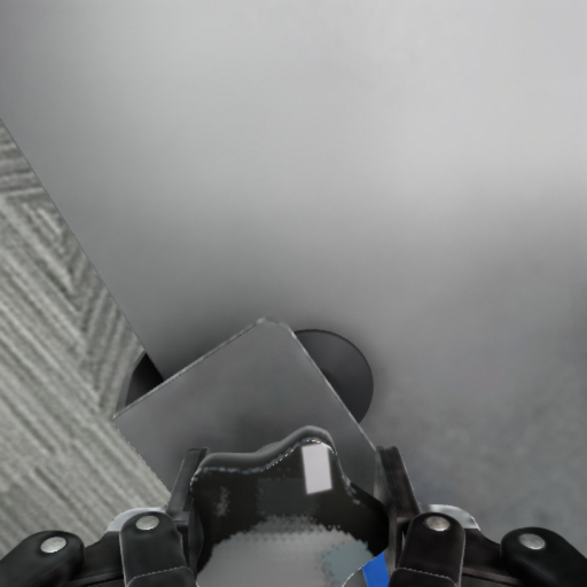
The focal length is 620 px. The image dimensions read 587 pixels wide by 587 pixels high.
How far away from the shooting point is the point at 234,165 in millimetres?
222

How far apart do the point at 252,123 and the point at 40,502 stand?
1137 millimetres

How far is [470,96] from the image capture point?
0.219 metres

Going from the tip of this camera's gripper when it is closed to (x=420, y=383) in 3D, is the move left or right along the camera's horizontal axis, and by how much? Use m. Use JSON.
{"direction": "right", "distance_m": 0.050}

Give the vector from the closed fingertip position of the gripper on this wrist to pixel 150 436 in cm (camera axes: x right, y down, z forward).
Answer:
(-4.3, -0.9, 0.7)

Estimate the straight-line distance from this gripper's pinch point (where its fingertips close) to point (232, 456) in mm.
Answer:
35

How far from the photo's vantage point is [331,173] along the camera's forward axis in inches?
8.80

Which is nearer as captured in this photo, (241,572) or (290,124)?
(241,572)

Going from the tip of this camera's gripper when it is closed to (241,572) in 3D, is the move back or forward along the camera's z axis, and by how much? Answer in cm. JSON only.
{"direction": "back", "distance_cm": 3.1}

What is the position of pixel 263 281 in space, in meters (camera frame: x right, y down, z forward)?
(-0.011, -0.004, 0.232)

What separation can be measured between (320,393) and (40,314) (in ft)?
3.251

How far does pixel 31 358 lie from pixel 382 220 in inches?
39.48

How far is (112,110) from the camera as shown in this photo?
21.7 cm

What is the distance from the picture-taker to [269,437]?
7.48 inches

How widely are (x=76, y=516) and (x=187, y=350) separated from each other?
42.40 inches

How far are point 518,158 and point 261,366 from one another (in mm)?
121

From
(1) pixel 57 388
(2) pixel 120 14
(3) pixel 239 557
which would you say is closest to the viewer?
(3) pixel 239 557

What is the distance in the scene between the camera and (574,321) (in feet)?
0.782

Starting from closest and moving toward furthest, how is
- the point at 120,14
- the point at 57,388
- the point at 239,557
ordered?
the point at 239,557 → the point at 120,14 → the point at 57,388

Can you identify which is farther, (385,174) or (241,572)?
(385,174)

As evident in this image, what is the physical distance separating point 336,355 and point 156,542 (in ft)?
0.380

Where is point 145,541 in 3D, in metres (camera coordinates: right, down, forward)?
(-0.031, 0.051, 0.128)

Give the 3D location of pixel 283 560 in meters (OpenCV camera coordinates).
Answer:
(-0.002, 0.064, 0.150)

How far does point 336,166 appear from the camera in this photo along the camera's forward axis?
22.3cm

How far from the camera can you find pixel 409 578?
11.1cm

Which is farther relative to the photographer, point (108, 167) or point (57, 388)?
point (57, 388)

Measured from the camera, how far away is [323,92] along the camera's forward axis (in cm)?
21.7
